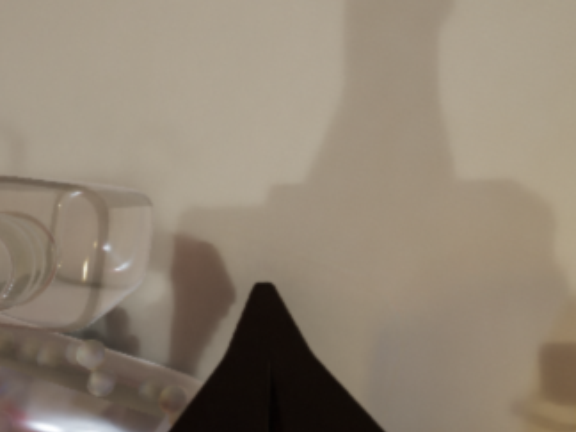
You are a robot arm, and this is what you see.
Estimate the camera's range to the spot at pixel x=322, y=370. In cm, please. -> Approx. 7.1 centimetres.
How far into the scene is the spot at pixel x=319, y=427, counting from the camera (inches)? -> Approx. 2.3 inches.
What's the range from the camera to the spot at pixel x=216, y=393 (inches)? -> Approx. 2.6 inches.
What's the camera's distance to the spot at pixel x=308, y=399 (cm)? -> Approx. 6.4 centimetres.
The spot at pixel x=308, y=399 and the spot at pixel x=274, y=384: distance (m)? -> Approx. 0.006 metres.
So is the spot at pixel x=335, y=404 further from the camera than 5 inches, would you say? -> Nope.
